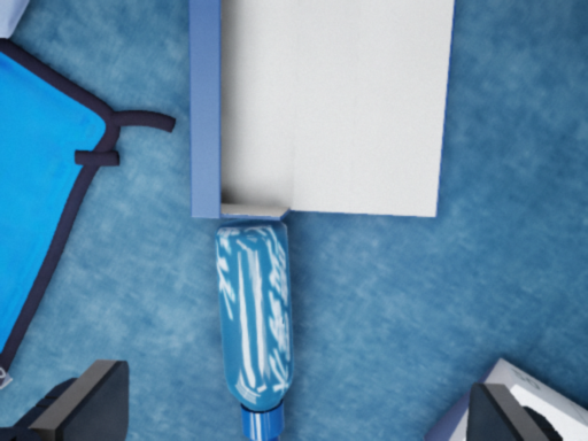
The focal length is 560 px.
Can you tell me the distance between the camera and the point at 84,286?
1.191 feet

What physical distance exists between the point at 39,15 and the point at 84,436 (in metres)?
0.291

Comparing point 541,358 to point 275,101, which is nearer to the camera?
point 275,101

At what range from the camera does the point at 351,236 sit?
340mm

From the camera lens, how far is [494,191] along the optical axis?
32.7 centimetres

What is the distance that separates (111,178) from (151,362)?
4.87 inches

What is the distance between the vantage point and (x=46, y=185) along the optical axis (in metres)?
0.347

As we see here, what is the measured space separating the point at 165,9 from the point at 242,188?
11.2 centimetres

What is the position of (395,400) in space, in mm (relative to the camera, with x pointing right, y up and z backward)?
(66, -116, -361)

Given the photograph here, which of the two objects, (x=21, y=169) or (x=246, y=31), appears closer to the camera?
(x=246, y=31)

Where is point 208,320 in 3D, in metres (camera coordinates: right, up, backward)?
(-0.055, -0.065, -0.360)

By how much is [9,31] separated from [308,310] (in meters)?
0.241

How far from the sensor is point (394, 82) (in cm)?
31.6

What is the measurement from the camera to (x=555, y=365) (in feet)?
1.137

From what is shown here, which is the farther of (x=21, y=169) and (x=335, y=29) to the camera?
(x=21, y=169)

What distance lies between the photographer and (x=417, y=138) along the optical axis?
1.054 feet

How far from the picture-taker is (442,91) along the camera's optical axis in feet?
1.032
